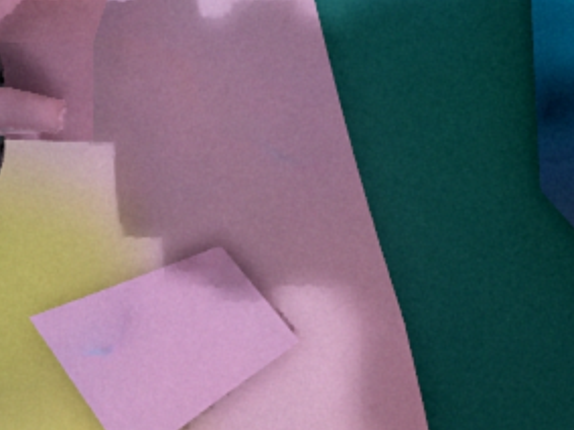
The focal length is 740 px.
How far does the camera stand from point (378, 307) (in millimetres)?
247

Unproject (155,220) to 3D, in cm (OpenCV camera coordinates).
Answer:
(-4.6, 0.1, 25.3)

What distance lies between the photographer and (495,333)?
0.247 m

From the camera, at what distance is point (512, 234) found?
0.807 ft

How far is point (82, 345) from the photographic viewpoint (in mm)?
250

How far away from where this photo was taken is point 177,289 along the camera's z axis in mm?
248

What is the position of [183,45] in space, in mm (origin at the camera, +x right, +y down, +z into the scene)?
(-36, -58, 251)

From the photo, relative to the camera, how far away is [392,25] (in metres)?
0.248

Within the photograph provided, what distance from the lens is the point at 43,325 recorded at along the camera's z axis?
0.253m

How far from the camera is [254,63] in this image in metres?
0.249

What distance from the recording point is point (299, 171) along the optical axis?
0.249 meters

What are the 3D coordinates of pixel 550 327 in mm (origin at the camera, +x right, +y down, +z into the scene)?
(84, 36, 246)

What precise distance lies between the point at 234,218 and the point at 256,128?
0.031 meters
